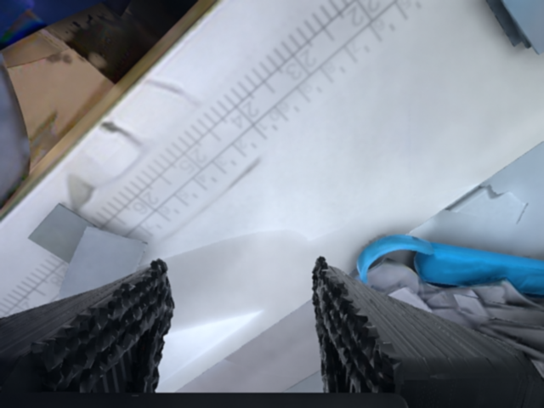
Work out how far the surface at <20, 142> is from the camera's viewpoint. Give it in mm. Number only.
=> 205
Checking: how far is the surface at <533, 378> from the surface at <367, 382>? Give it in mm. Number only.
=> 23
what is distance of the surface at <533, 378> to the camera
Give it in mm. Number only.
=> 62
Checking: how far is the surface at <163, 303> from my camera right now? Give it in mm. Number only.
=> 131
